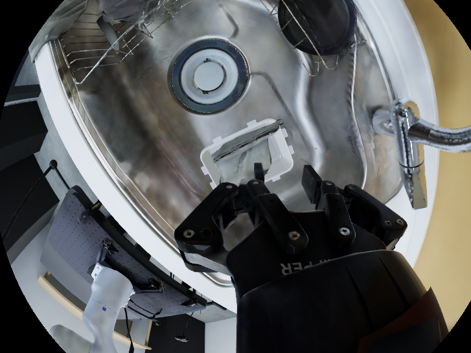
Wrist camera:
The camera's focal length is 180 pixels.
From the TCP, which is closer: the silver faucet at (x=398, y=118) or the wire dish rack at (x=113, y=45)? silver faucet
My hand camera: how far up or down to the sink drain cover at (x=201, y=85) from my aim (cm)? up 10.1
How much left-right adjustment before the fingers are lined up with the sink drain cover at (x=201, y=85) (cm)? left 14.8
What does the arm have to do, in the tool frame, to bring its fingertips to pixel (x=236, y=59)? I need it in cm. left 6.0, up 16.1 and forward 28.9
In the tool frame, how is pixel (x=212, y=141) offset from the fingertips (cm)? left 12.1, down 3.8 and forward 25.5
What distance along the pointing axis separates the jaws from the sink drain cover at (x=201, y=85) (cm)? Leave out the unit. 28.5
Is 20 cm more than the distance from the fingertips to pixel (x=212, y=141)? no
